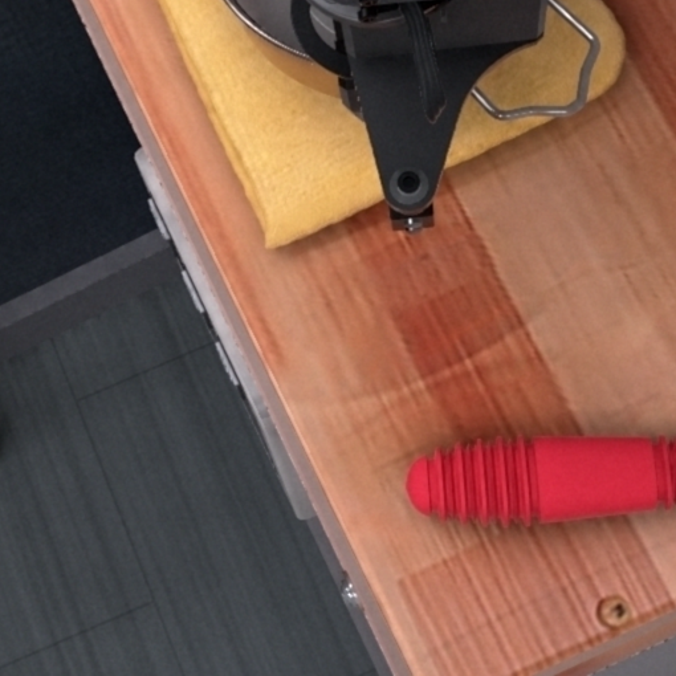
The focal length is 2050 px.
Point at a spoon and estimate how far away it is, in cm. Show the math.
Pixel: (507, 487)
Edge pixels: (545, 436), (550, 522)
Span in the image = √((550 - 545)² + (522 - 436)²) = 86 px
Real span ≈ 2.3 cm
Depth = focal length × real span / span in the image = 2050 × 2.3 / 86 = 54.8 cm
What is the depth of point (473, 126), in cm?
58.7
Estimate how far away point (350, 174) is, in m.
0.585
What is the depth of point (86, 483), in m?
1.346
